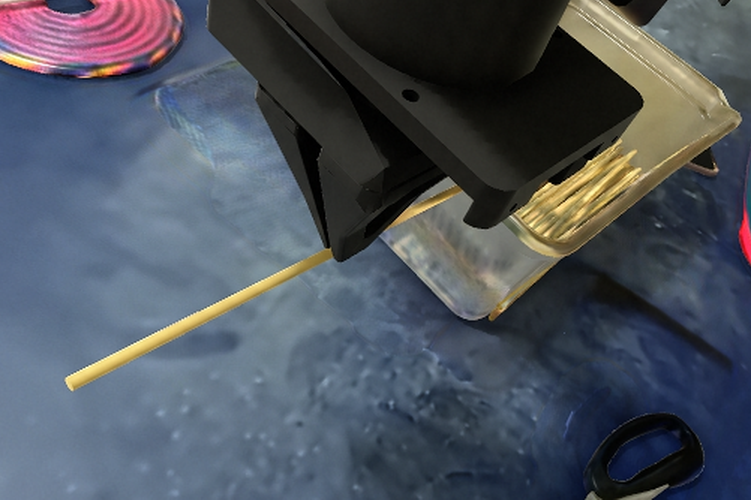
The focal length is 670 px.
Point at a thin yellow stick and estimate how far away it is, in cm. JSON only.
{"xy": [203, 315], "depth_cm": 19.6}
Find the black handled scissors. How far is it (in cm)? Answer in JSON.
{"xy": [672, 475], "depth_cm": 37.7}
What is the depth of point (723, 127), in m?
0.479
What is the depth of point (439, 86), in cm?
14.9
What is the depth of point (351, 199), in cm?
16.8
